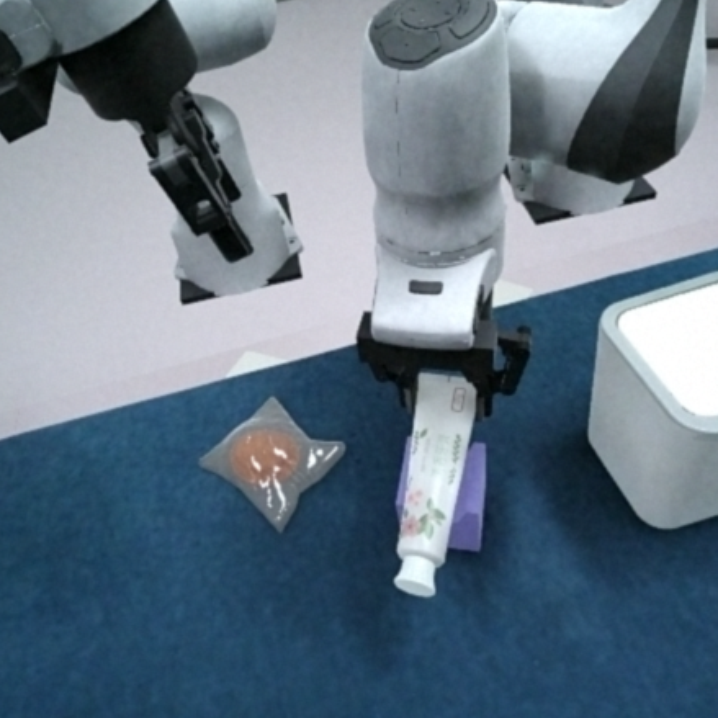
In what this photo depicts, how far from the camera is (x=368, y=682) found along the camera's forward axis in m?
0.555

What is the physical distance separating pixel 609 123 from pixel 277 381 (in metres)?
0.502

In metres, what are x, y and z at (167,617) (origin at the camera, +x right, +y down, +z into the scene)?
(-0.176, 0.237, 0.615)

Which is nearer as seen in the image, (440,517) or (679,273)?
(440,517)

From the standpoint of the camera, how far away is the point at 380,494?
0.670m

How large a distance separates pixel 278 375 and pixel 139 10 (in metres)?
0.492

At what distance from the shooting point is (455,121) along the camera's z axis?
35.1 centimetres

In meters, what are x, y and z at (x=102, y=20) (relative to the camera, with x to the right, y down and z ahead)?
(-0.135, -0.178, 0.341)

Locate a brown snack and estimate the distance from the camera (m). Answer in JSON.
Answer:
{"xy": [255, 465], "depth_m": 0.676}

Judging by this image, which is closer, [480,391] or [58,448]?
[480,391]

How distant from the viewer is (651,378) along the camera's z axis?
1.685ft

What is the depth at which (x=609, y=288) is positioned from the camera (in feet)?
2.678

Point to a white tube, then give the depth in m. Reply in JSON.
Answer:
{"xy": [429, 522], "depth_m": 0.515}

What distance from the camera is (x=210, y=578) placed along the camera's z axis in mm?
635

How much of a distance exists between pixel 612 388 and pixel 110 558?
503mm

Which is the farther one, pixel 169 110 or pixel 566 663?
pixel 566 663

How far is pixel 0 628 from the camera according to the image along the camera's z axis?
629mm

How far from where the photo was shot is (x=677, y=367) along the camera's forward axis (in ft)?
1.700

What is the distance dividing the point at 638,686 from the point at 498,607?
0.386 ft

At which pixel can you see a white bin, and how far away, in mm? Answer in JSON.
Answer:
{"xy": [679, 360], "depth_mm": 522}
